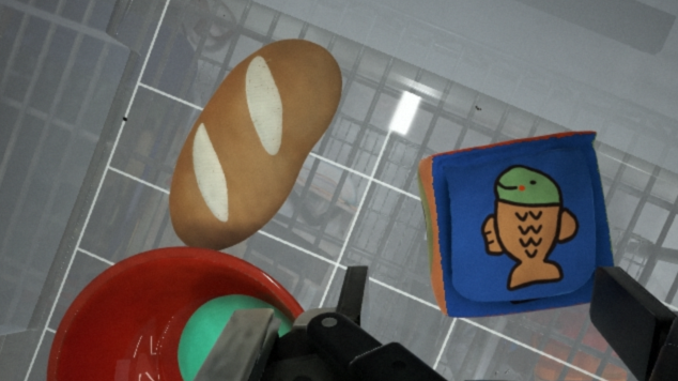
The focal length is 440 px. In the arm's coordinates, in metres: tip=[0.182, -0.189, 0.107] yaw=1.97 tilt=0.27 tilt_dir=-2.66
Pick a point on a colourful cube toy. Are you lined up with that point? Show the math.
Colourful cube toy: pixel (518, 231)
Spot straight below the gripper: (467, 268)
Error right in the image ≈ 0.021 m
Error up in the image ≈ 0.016 m
Image right, in the arm's axes = (cos(yaw), sin(yaw)) = (cos(1.97), sin(1.97)) = (-0.389, 0.921)
Image up, in the arm's axes = (-sin(yaw), cos(yaw)) = (-0.921, -0.389)
Move = error right × image right + error up × image up = 0.021 × (-0.389, 0.921) + 0.016 × (-0.921, -0.389) = (-0.023, 0.013) m
New position = tip + move = (0.182, -0.189) + (-0.023, 0.013) = (0.159, -0.176) m
Length of the move = √((-0.023)² + 0.013²) = 0.026 m
Lined up (within 0.02 m)? 0.026 ≥ 0.02, so no
